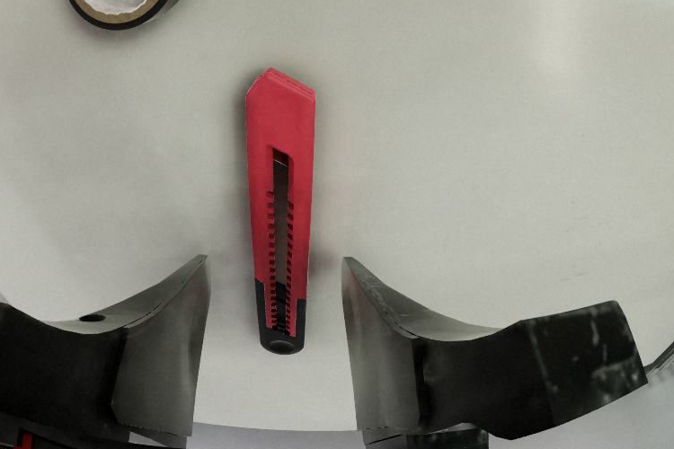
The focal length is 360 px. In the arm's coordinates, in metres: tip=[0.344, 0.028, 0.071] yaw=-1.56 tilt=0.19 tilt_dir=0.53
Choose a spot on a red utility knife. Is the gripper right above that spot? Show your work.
Red utility knife: pixel (277, 183)
Going straight down, the gripper lands at: (275, 243)
Gap right in the picture ~ 0.001 m
Gap up in the picture ~ 0.030 m
Picture right, in the arm's axes = (cos(yaw), sin(yaw)) = (cos(-1.56), sin(-1.56)) = (0.011, -1.000)
Picture up, in the arm's axes = (-sin(yaw), cos(yaw)) = (1.000, 0.011)
Move = gap right * picture right + gap up * picture up = 0.001 * (0.011, -1.000) + 0.030 * (1.000, 0.011) = (0.030, -0.001) m
Target = tip + move = (0.344, 0.028) + (0.030, -0.001) = (0.374, 0.027) m
Distance to move = sqrt(0.030**2 + (-0.001)**2) = 0.030 m
Lined up (within 0.02 m)? 0.030 >= 0.02, so no
